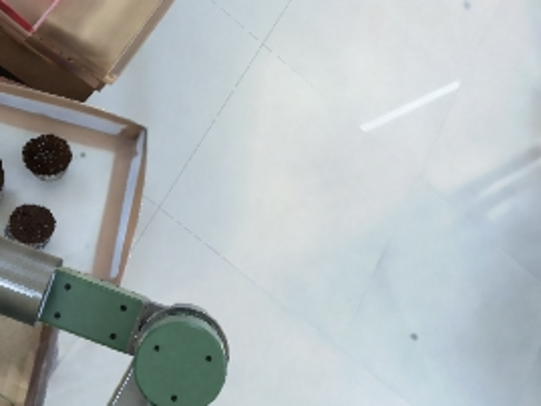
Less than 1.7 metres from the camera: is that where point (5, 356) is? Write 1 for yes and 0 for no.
1

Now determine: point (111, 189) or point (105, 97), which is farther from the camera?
Point (105, 97).

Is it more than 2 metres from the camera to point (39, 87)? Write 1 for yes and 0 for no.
0

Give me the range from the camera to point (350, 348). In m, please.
About 2.20 metres.

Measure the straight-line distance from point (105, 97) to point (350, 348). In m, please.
About 0.94 metres.

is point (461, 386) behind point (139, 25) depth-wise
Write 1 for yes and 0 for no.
1

